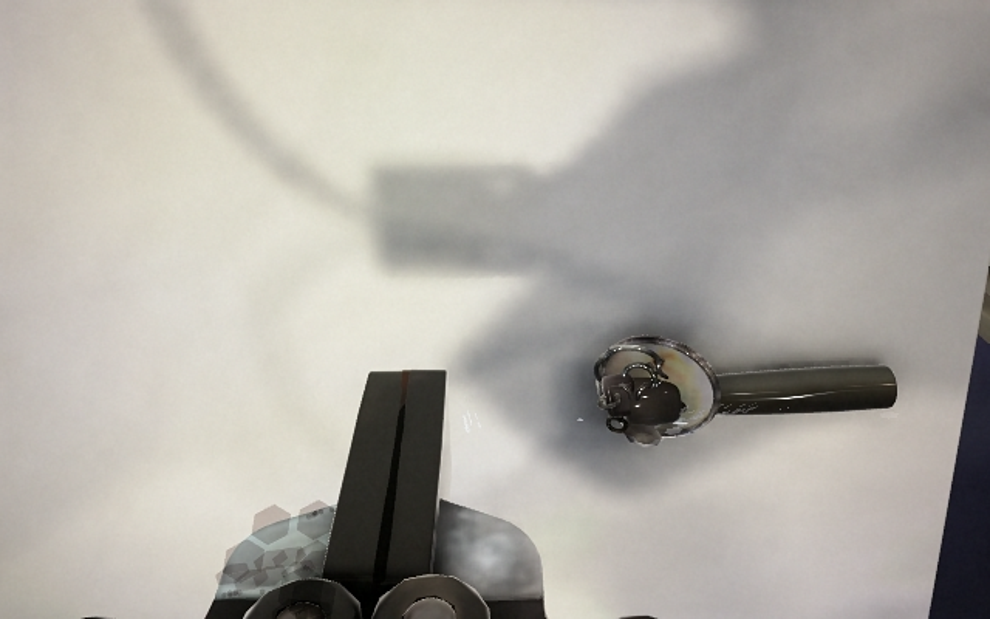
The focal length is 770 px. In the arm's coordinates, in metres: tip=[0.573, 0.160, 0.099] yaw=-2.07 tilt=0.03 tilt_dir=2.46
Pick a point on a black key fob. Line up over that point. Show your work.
Black key fob: at (642, 390)
Spot straight below the gripper: (441, 211)
Gap right in the picture ~ 0.049 m
Gap up in the picture ~ -0.044 m
Picture right, in the arm's axes = (cos(yaw), sin(yaw)) = (cos(-2.07), sin(-2.07)) = (-0.479, -0.878)
Picture up, in the arm's axes = (-sin(yaw), cos(yaw)) = (0.878, -0.479)
Move = gap right * picture right + gap up * picture up = 0.049 * (-0.479, -0.878) + (-0.044) * (0.878, -0.479) = (-0.062, -0.022) m
Goal = tip + move = (0.573, 0.160) + (-0.062, -0.022) = (0.511, 0.138) m
Length of the move = sqrt((-0.062)**2 + (-0.022)**2) = 0.066 m
Lined up before moving (within 0.02 m)? 0.066 >= 0.02, so no
